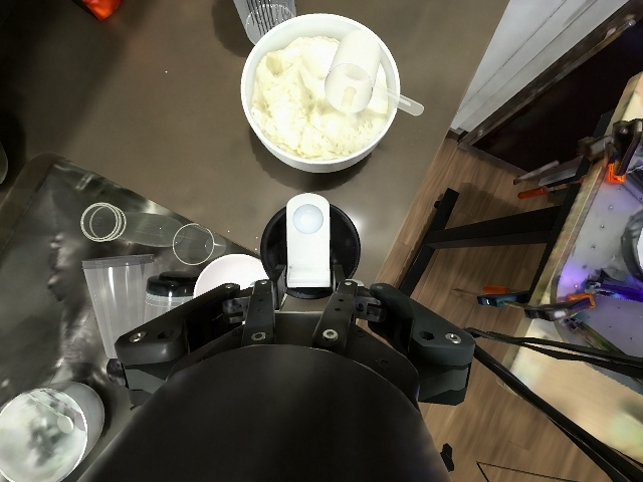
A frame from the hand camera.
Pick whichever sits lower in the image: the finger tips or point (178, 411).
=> Point (178, 411).
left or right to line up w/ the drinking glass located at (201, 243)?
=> left
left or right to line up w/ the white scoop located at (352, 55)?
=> right
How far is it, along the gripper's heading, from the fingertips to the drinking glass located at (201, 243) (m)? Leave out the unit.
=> 0.270
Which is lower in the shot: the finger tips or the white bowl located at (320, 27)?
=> The finger tips.
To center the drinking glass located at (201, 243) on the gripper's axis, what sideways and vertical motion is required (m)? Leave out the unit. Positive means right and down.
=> (-0.248, 0.036)
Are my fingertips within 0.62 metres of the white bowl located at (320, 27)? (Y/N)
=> Y.
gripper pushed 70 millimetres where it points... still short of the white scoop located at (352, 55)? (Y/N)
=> N.
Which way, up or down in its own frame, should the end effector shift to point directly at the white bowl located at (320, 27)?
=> up
